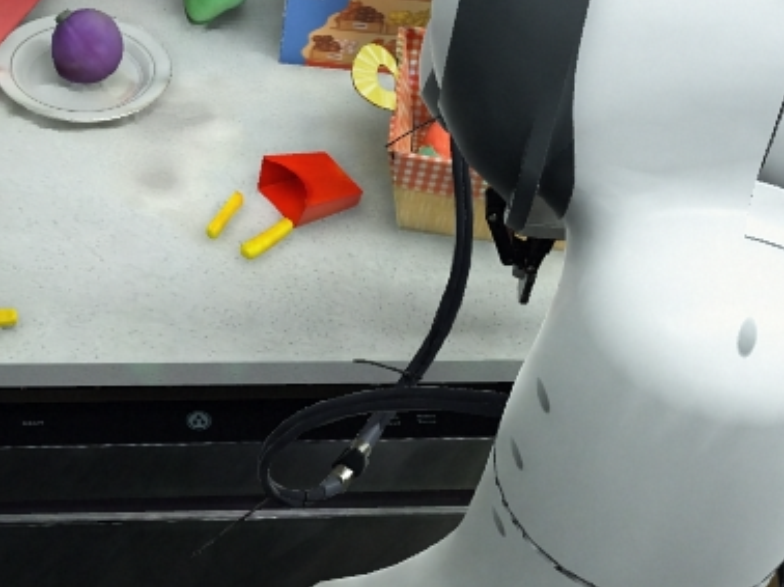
1. Tell me how wide the red french fry holder @ (301, 183) is. Use a full sentence.
A grasp on the red french fry holder @ (301, 183) requires a jaw opening of about 0.07m.
2. Planning a pinch grasp on the purple toy vegetable @ (90, 40): how wide is it? Use a full sentence.
The purple toy vegetable @ (90, 40) is approximately 0.06m in width.
3. How distant is the purple toy vegetable @ (90, 40) from the red french fry holder @ (301, 183)? Use a full sentence.
The straight-line distance between the red french fry holder @ (301, 183) and the purple toy vegetable @ (90, 40) is 0.23m.
